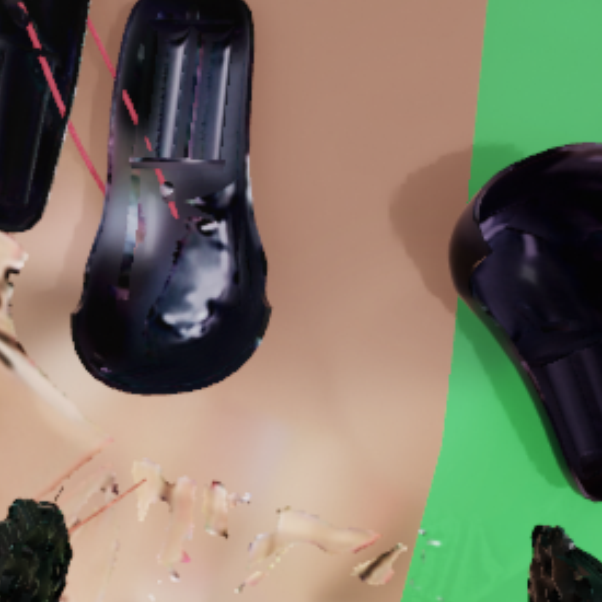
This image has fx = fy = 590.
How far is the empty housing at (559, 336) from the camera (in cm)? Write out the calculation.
Actual span ~ 13.1 cm
Opposite edges: (546, 151), (570, 488)
Apparent span = sqrt((570 - 546)**2 + (488 - 151)**2) = 338 px
Depth = focal length * actual span / apparent span = 590 * 13.1 / 338 = 22.9 cm
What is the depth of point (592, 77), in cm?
25.8
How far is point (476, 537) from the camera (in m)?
0.247
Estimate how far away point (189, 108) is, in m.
0.217
